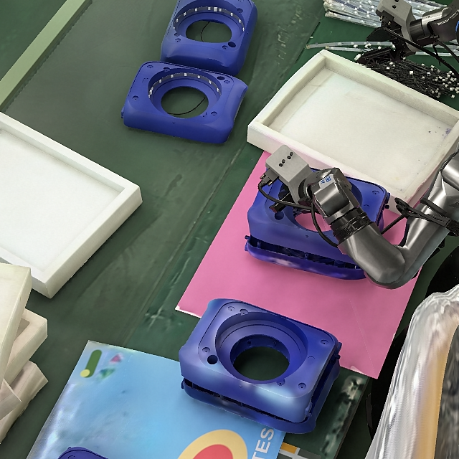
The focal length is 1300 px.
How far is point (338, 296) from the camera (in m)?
2.288
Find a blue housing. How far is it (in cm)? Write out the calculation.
Location: (219, 87)
Edge pixels: (128, 91), (237, 112)
Apparent size = sqrt((237 - 128)^2 + (112 - 91)^2) = 111 px
Real size: about 22.1 cm
Distance from the camera = focal length * real size / apparent size = 1300 * 22.1 / 111 = 258.8 cm
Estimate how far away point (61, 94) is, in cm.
264.8
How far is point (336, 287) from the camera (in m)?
2.302
